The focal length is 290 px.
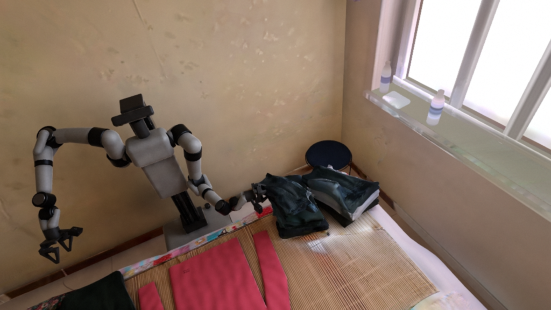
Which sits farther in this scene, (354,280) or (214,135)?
(214,135)

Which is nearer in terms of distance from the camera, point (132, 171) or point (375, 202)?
point (375, 202)

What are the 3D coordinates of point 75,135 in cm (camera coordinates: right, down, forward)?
(-87.9, -8.4, 128.2)

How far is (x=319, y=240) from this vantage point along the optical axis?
1.532 meters

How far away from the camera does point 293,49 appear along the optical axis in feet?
6.163

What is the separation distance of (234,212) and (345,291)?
1264mm

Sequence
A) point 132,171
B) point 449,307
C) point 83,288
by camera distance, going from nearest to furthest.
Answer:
point 449,307
point 83,288
point 132,171

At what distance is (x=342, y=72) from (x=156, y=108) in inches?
51.90

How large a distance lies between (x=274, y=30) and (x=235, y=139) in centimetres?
77.8

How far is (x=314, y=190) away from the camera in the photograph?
1600 mm

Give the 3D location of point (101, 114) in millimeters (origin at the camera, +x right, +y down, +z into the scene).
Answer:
(-956, -224, 1609)

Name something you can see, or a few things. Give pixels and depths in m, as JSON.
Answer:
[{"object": "folded dark clothing", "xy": [301, 226], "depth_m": 1.509}, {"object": "pinkish-red garment", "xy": [202, 276], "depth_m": 1.443}, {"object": "bamboo mat", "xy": [326, 256], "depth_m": 1.459}, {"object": "round stool", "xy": [320, 150], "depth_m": 2.210}]

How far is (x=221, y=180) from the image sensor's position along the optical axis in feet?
7.458

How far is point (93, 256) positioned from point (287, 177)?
1620 mm

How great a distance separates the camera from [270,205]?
1.752 metres

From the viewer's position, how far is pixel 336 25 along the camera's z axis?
1.909 meters

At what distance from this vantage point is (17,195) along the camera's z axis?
1.672 m

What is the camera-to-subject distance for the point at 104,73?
1.497m
